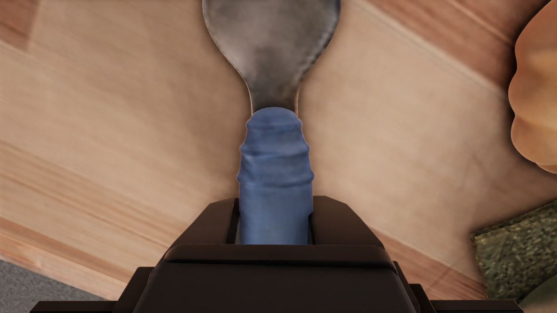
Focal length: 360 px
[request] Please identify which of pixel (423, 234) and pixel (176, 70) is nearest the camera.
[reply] pixel (176, 70)
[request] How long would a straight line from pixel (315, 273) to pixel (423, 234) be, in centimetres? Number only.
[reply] 10.4
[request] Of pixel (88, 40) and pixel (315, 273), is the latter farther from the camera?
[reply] No
